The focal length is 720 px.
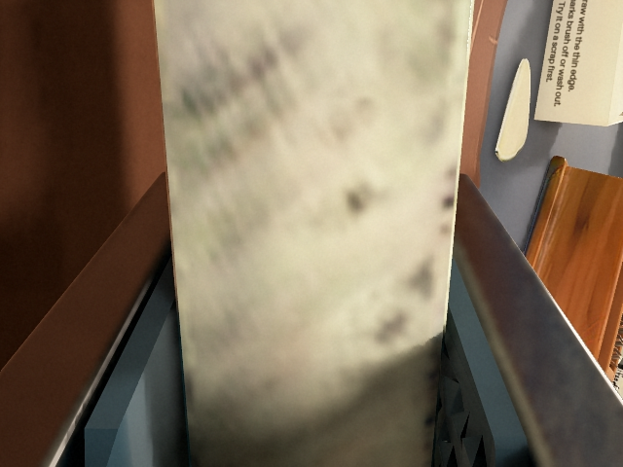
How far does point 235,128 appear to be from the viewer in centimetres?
4.9

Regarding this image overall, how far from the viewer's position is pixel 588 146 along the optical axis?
61.5 centimetres

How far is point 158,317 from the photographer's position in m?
0.06

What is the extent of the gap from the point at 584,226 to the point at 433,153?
1.531 ft

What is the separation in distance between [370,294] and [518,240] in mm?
441

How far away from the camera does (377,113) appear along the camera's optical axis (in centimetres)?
4.8

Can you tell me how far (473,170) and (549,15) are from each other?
0.462ft

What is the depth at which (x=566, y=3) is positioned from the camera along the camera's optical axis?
0.42 m

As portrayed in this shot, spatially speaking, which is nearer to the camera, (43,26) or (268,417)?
(268,417)

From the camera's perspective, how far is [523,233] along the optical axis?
0.48 meters

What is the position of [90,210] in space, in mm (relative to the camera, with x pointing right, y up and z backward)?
(-46, 5, -151)

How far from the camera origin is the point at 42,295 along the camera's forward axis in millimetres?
145

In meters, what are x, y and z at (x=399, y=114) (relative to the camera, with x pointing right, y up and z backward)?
(0.006, 0.008, -0.048)

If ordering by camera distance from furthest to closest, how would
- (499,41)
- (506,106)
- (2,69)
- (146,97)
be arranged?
(506,106)
(499,41)
(146,97)
(2,69)

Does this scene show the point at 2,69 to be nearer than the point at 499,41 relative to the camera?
Yes

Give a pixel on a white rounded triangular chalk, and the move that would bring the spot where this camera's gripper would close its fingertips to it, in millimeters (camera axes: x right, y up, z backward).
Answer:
[516,123], offset (113, 62, -303)

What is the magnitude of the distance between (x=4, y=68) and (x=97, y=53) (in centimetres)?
2.2

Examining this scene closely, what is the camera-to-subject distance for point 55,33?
135 millimetres
